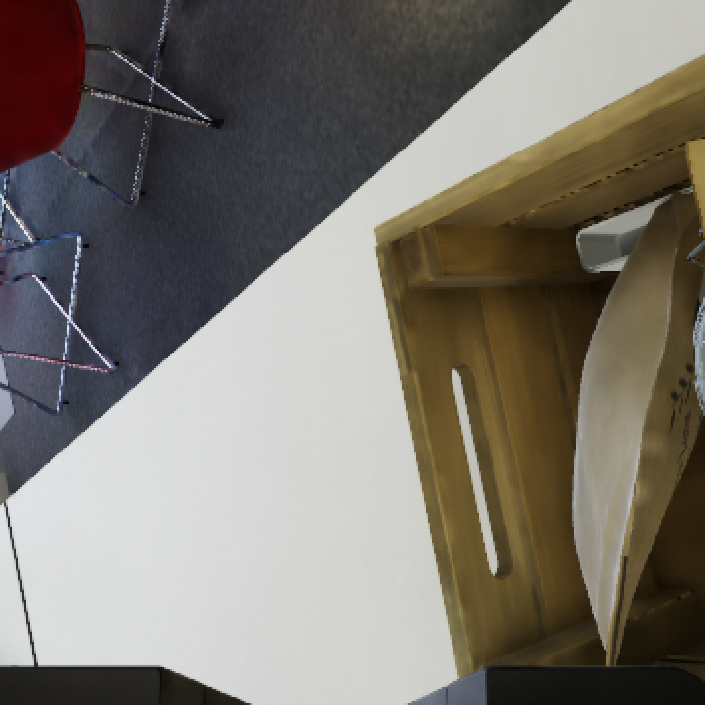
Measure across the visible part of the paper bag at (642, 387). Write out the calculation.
Actual span ≈ 18.0 cm
Opposite edges: (621, 643), (658, 206)
Span in the image = √((658 - 621)² + (643 - 206)²) = 439 px
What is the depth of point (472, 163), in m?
0.514
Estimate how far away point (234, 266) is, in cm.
209.3
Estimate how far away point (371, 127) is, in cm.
167.7
